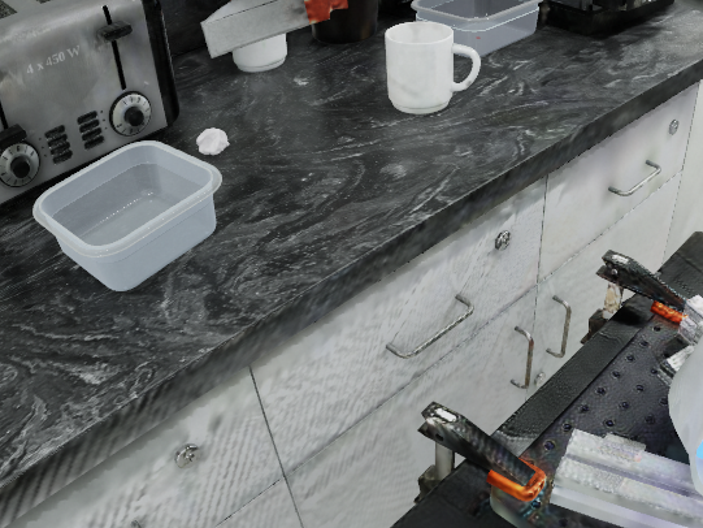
1. So is the translucent plastic container at pixel 94,223 further from the camera than 200 centimeters, would you say?
nope
2. Give the depth of the spot at pixel 269,236 relative to the camera. Answer in cm. Digits only.
62.5
3. nearer the camera? the spot at pixel 590,232 or the spot at pixel 5,412
spot at pixel 5,412
4. Which one is closer to the lens, the spot at pixel 456,152 or the spot at pixel 278,329, in this image?
spot at pixel 278,329
5. what depth is the spot at pixel 79,74 at
Answer in cm. Digits only.
69.2
6. The spot at pixel 255,138 — depth, in cm? Digits only.
77.6
7. Estimate the distance that separates the spot at pixel 255,138 and the translucent plastic container at pixel 94,223. Answer in cm. Digits only.
21.3
